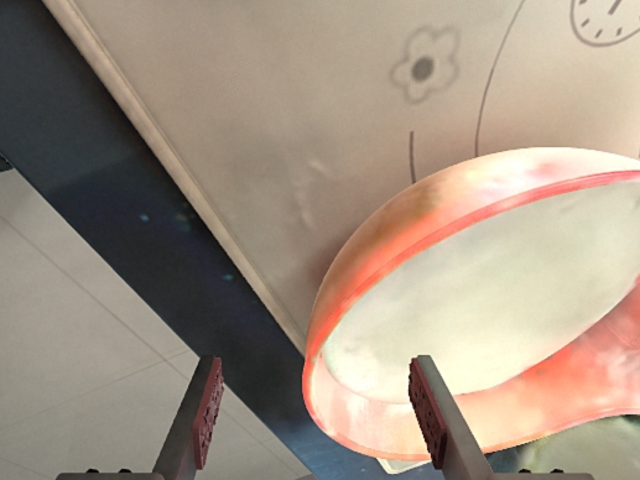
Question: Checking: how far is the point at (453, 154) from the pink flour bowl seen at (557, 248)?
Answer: 5.3 centimeters.

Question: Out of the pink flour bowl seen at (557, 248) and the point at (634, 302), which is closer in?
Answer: The pink flour bowl seen at (557, 248).

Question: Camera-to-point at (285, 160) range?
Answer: 16.9 centimeters.

